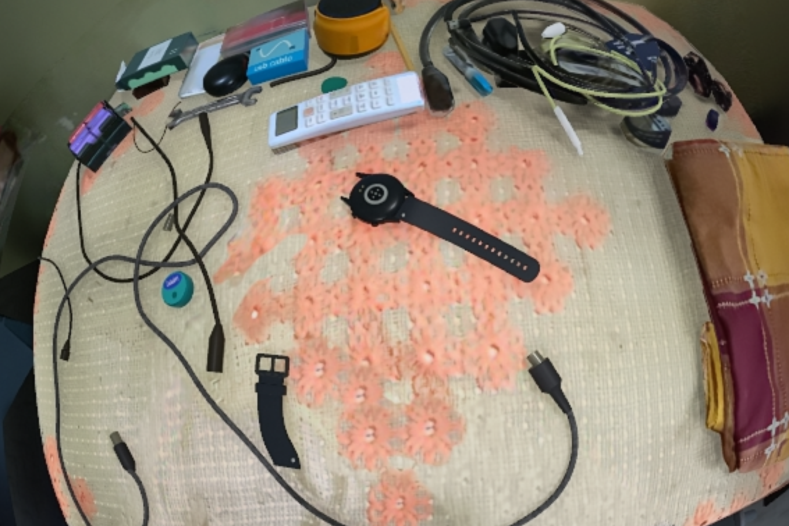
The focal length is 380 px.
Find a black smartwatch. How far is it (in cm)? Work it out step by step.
Pixel: (391, 205)
Edges: (352, 188), (539, 268)
Size in pixels = sqrt((539 - 352)^2 + (268 - 188)^2) = 203 px
Physical size ≈ 16.0 cm
Distance = focal length * physical size / size in pixels = 380 * 16.0 / 203 = 30.0 cm
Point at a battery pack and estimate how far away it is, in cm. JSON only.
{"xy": [106, 131], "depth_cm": 30.3}
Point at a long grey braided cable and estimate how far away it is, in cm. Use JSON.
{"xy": [546, 381], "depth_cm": 25.0}
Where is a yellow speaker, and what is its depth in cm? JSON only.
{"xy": [358, 24], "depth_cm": 28.4}
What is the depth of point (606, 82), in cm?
30.3
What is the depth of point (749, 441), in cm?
22.4
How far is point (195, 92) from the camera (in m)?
0.327
